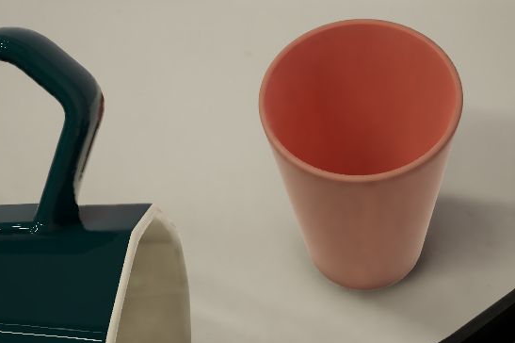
What's the grasp width for the pink cup @ (395, 118)?
=> 0.084 meters.
What's the range from the camera to the pink cup @ (395, 118)?
=> 0.536 meters.
